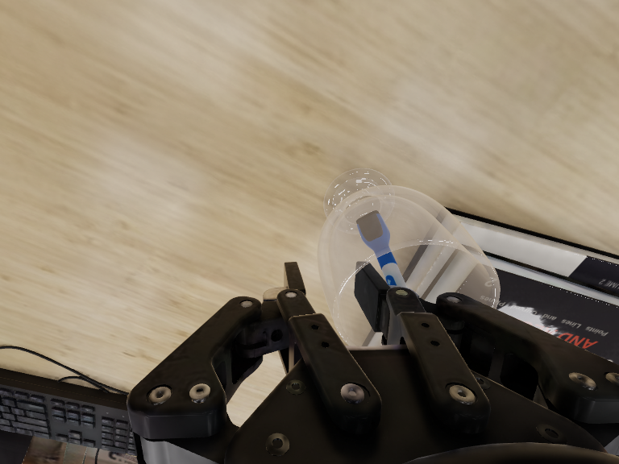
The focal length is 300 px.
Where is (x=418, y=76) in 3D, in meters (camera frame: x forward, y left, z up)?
(0.229, -0.076, 0.113)

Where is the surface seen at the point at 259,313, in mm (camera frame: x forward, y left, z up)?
(114, 20, -31)

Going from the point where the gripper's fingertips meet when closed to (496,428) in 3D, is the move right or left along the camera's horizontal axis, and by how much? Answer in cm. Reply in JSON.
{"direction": "right", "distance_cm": 3.4}

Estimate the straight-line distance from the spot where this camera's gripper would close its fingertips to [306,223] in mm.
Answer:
112

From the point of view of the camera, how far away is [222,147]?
242 millimetres

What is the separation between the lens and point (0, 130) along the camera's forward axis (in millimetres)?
221

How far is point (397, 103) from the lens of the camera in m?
0.237

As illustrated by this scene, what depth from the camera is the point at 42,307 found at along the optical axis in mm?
308

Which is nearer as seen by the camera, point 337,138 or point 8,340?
point 337,138

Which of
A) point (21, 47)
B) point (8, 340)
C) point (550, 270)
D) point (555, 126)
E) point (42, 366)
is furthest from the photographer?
point (42, 366)

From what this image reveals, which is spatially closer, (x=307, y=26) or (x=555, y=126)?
(x=307, y=26)

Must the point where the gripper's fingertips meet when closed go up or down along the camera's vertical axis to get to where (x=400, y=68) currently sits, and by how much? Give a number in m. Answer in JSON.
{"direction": "up", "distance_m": 0.143}

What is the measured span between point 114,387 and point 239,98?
15.93 inches

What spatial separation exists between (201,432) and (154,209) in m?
0.237

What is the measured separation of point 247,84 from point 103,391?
0.426 m

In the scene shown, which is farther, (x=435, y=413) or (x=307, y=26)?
(x=307, y=26)

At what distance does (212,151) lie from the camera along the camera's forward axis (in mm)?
243

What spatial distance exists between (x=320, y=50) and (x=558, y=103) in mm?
181

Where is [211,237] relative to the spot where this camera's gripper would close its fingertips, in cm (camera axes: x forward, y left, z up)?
(10.6, 10.3, 2.1)

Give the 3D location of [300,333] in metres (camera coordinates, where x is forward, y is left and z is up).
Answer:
(0.093, 0.004, -0.031)

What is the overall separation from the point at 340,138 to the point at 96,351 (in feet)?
1.236

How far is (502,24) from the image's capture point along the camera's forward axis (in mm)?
219

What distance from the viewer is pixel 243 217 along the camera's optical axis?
0.895 feet

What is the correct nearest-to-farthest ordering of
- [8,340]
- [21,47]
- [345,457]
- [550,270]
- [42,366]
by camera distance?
[345,457] < [21,47] < [550,270] < [8,340] < [42,366]

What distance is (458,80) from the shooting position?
0.765ft

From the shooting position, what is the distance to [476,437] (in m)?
0.072

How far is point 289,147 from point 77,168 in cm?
18.4
